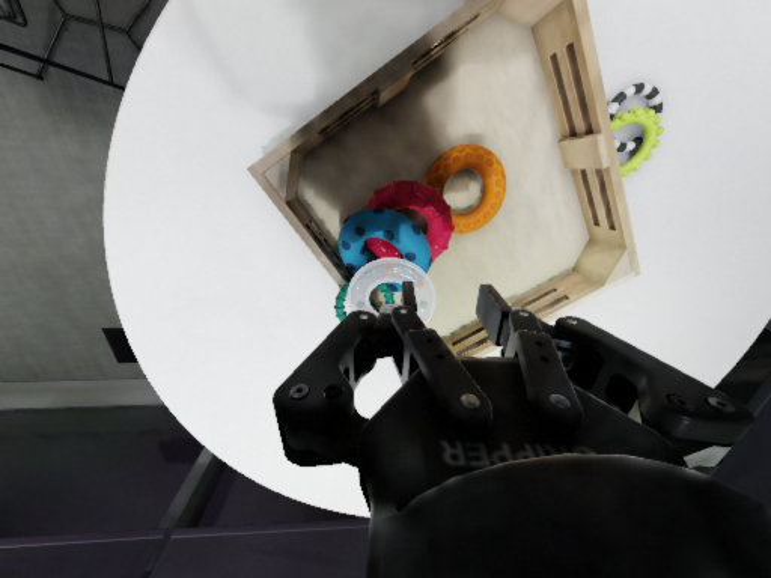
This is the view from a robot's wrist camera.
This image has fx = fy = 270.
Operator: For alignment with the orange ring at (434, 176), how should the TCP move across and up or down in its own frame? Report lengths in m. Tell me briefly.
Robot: Shift 0.005 metres to the right and 0.061 metres up.
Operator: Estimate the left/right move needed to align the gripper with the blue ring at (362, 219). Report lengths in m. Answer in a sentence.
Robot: The TCP must translate sideways to align with the blue ring at (362, 219), by 0.062 metres to the left.
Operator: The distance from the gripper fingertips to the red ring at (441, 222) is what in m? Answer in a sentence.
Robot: Measured at the fingertips, my distance to the red ring at (441, 222) is 0.105 metres.
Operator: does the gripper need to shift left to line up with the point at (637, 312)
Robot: No.
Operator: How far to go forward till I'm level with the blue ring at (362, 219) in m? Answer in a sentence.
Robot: The along-axis distance from the fingertips to the blue ring at (362, 219) works out to 0.084 metres.
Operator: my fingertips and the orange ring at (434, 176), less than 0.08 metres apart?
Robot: No.
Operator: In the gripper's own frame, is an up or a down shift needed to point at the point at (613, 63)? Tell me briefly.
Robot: Move the gripper up.
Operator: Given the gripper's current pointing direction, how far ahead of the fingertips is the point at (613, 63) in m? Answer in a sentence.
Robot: The approach-axis offset between the TCP and the point at (613, 63) is 0.179 metres.
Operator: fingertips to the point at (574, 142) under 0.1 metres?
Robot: No.
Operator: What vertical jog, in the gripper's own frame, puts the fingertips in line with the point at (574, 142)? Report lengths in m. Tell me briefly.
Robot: Shift 0.091 metres up.
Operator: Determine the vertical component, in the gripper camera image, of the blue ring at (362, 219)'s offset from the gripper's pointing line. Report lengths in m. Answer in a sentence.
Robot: To bring the jaws onto the blue ring at (362, 219) vertically in the wrist view, the gripper should travel 0.029 metres up.
